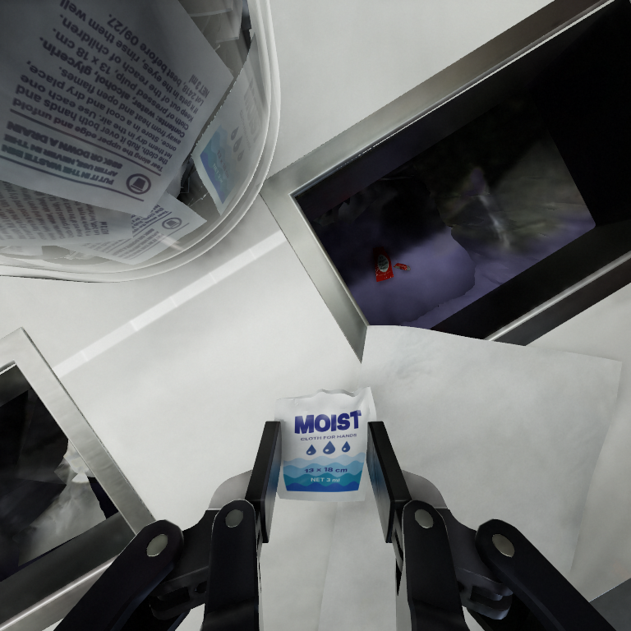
what is distance of the hand wipe packet near [316, 450] to the camera -> 116 millimeters
what is distance of the torn red sauce packet near [385, 274] to the camera -> 527 millimeters
what is distance of point [285, 587] to the camera -> 182 millimeters
what is distance of point [309, 296] to the camera -> 169 millimeters
what is distance of point [559, 67] to the camera -> 210 millimeters
what is distance of point [234, 275] to the camera -> 167 millimeters
Distance of point [274, 449] from the lens? -> 99 millimeters
